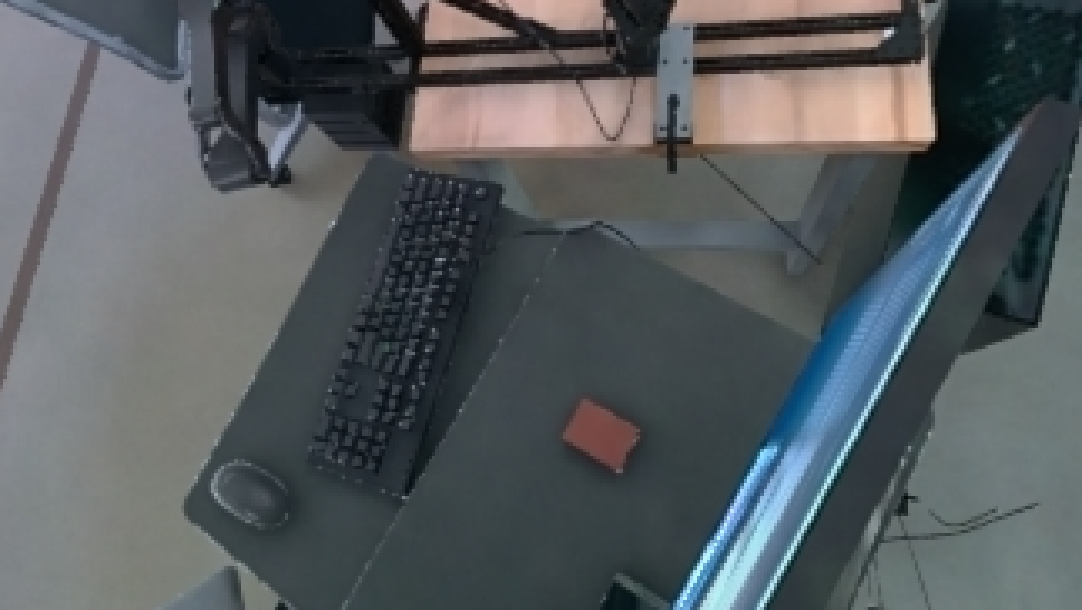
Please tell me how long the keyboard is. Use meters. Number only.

0.440

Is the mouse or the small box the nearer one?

small box

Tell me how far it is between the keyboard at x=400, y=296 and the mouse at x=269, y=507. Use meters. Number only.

0.322

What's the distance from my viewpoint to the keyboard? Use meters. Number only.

0.966

